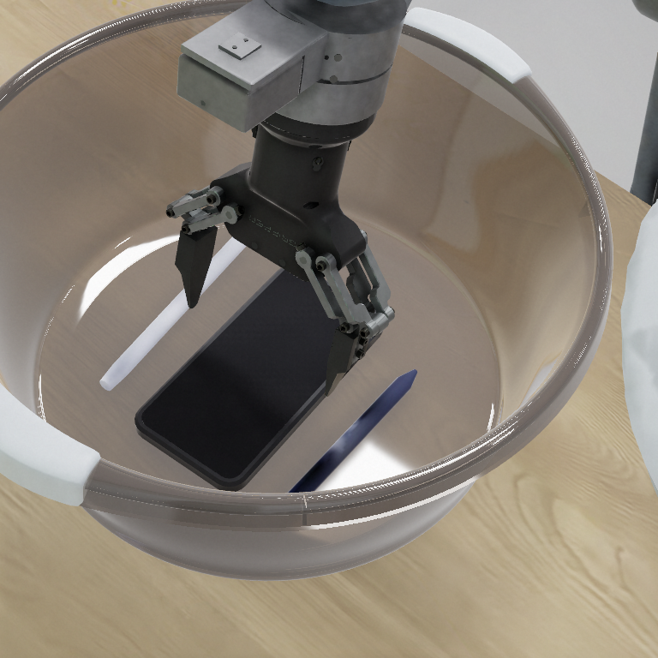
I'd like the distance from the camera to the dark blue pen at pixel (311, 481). About 78.2 centimetres.
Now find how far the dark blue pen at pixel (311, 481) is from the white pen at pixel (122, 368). About 14.1 centimetres.
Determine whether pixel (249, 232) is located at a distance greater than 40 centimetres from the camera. Yes.
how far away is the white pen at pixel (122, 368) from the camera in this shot About 82.6 centimetres.
